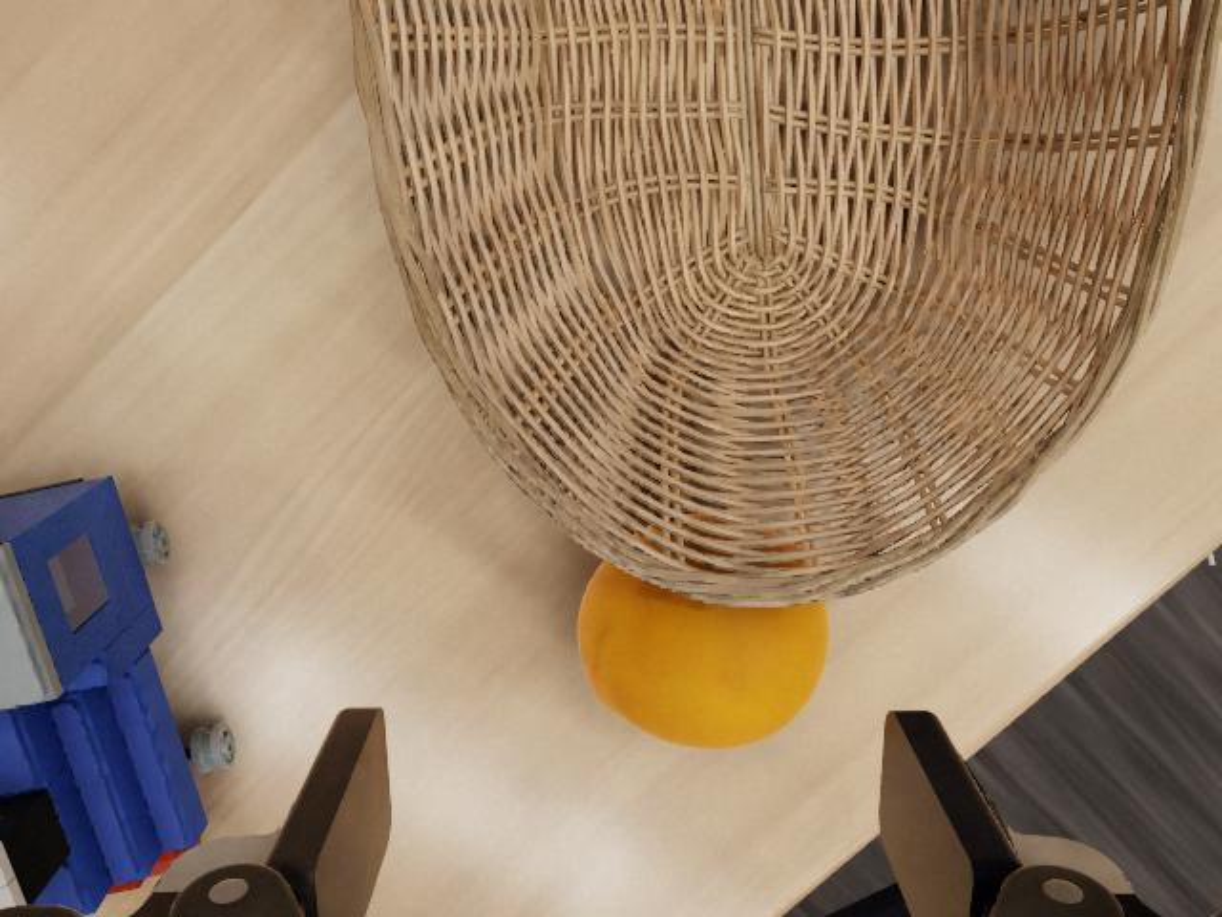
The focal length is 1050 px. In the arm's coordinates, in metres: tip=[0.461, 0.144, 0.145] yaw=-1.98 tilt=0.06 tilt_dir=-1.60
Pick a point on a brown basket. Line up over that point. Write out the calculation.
Brown basket: at (760, 170)
Spot straight below the gripper: (602, 531)
Error right in the picture ≈ 0.036 m
Error up in the picture ≈ 0.089 m
Picture right, in the arm's axes = (cos(yaw), sin(yaw)) = (cos(-1.98), sin(-1.98)) = (-0.398, -0.917)
Picture up, in the arm's axes = (-sin(yaw), cos(yaw)) = (0.917, -0.398)
Move = error right * picture right + error up * picture up = 0.036 * (-0.398, -0.917) + 0.089 * (0.917, -0.398) = (0.067, -0.068) m
Target = tip + move = (0.461, 0.144) + (0.067, -0.068) = (0.528, 0.076) m
Distance to move = sqrt(0.067^2 + (-0.068)^2) = 0.095 m
Lined up already (within 0.02 m)? 0.095 >= 0.02, so no
